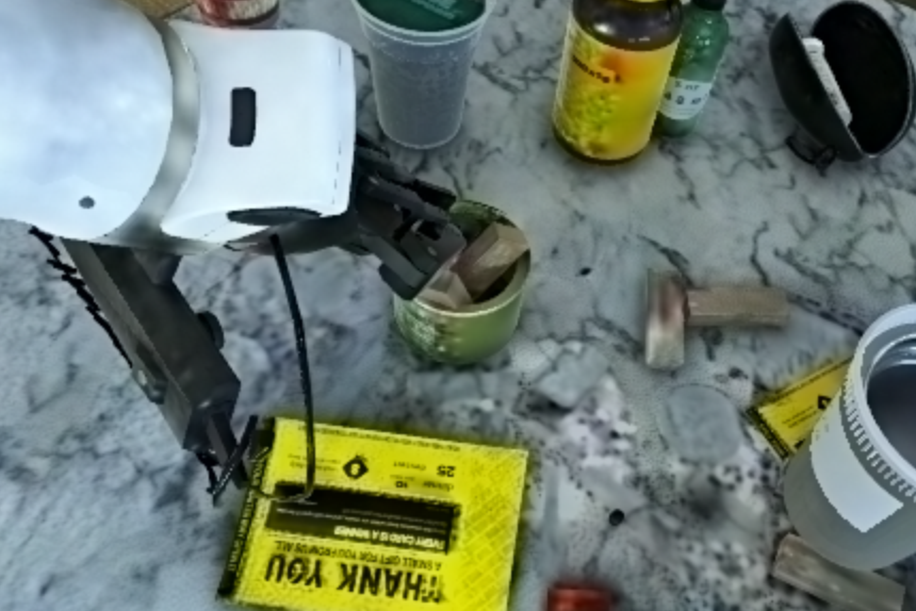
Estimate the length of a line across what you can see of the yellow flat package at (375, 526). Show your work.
Physical size ≈ 15.3 cm
Opposite edges: (240, 509), (515, 545)
Size in the image = √((515 - 240)² + (545 - 509)²) = 277 px
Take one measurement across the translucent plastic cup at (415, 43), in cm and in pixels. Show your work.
Physical size ≈ 8.1 cm
Opposite edges: (368, 55), (481, 28)
Size in the image = √((481 - 368)² + (55 - 28)²) = 116 px
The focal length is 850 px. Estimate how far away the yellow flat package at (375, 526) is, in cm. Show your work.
Depth = focal length × physical size / size in the image = 850 × 15.3 / 277 = 46.9 cm
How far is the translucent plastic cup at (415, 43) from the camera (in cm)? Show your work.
Depth = focal length × physical size / size in the image = 850 × 8.1 / 116 = 59.4 cm
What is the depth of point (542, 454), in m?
0.534
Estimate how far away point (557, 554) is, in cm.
50.1
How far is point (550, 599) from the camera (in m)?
0.481
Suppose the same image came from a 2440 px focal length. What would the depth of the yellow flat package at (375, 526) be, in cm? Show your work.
Depth = focal length × physical size / size in the image = 2440 × 15.3 / 277 = 134.8 cm
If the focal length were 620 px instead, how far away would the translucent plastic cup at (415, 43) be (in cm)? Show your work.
Depth = focal length × physical size / size in the image = 620 × 8.1 / 116 = 43.3 cm
